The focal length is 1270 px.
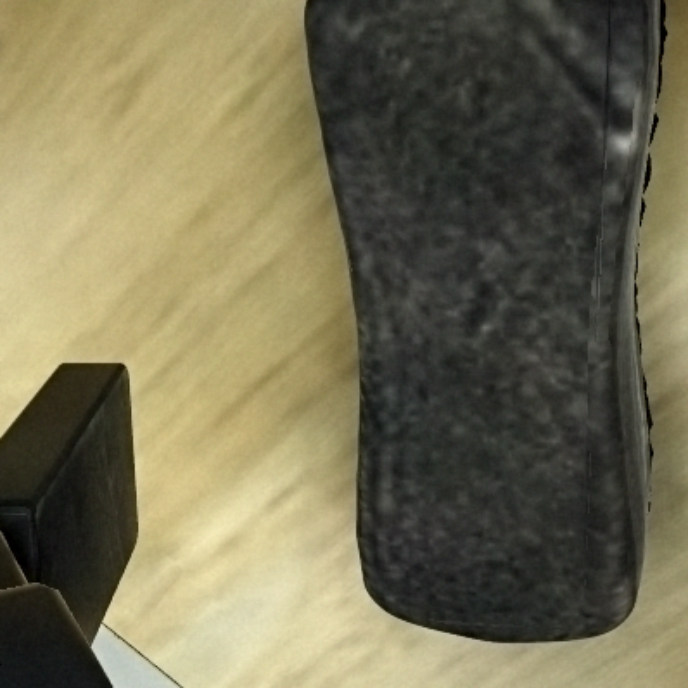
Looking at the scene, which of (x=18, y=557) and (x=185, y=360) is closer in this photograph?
(x=18, y=557)

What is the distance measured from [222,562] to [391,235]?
4.31 inches

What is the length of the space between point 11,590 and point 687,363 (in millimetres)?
174

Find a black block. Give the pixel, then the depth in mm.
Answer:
(505, 360), 203 mm

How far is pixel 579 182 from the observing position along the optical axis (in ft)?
0.609

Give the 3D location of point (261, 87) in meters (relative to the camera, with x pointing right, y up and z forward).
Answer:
(-0.014, 0.045, 0.223)

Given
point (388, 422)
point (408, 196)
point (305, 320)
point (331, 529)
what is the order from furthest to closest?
point (331, 529) > point (305, 320) > point (388, 422) > point (408, 196)

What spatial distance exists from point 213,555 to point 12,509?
17.9cm

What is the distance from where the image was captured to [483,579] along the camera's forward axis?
8.90 inches

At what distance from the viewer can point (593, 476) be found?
209 mm

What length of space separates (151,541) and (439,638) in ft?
0.216

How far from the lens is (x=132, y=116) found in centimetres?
23.2

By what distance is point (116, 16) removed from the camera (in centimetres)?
22.3

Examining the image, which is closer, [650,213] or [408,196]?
[408,196]

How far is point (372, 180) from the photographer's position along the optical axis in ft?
0.634

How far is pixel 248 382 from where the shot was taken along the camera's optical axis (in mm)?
255

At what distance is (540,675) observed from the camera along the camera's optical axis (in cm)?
27.4

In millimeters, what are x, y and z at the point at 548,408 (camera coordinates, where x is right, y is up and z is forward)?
(33, -10, 206)
